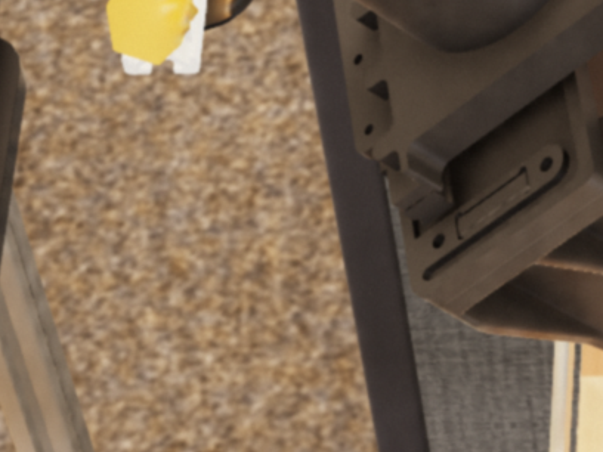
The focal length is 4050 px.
How far is point column 355, row 282 from where the picture was taken in metres? Leave out the unit. 1.45
How far does the camera sit from point column 355, row 216 in metres? Leave out the unit. 1.43
So how far away from us is point column 333, row 344 in this picture in metres? Leave out the unit. 1.63
